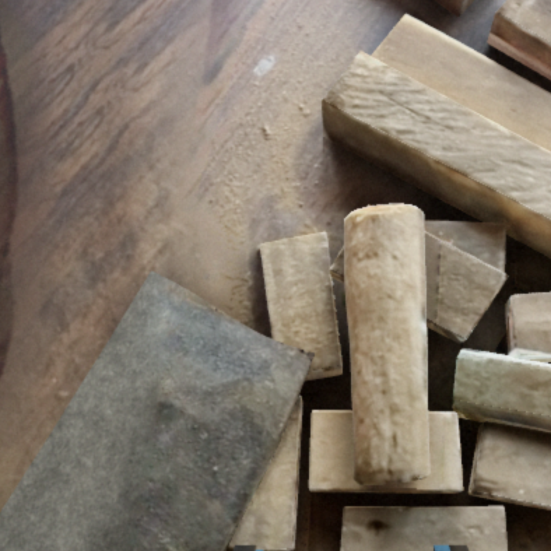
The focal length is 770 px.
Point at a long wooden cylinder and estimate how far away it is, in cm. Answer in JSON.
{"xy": [376, 232], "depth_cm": 20.4}
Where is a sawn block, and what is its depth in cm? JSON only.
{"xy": [474, 154], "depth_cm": 23.2}
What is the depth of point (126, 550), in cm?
22.1
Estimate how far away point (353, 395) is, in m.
0.209
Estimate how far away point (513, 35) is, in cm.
25.3
